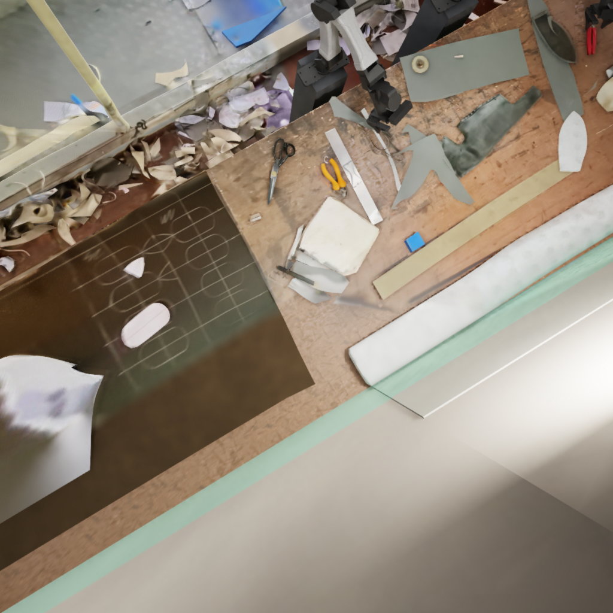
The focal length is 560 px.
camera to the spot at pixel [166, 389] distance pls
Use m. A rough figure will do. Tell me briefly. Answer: 2.1 metres, roughly.
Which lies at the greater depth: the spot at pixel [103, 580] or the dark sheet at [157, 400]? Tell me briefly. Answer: the dark sheet at [157, 400]
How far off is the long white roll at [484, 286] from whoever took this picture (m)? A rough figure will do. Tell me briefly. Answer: Close to 2.1 metres.
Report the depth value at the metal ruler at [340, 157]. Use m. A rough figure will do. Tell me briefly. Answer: About 2.1 metres from the camera.
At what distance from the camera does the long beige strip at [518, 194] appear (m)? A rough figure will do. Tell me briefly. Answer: Around 2.2 metres.
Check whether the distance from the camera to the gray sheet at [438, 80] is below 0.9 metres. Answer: No
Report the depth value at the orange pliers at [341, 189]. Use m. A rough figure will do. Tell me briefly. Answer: It's 2.1 metres away.
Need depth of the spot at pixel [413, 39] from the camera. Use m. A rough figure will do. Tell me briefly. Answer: Roughly 2.5 metres from the viewpoint.
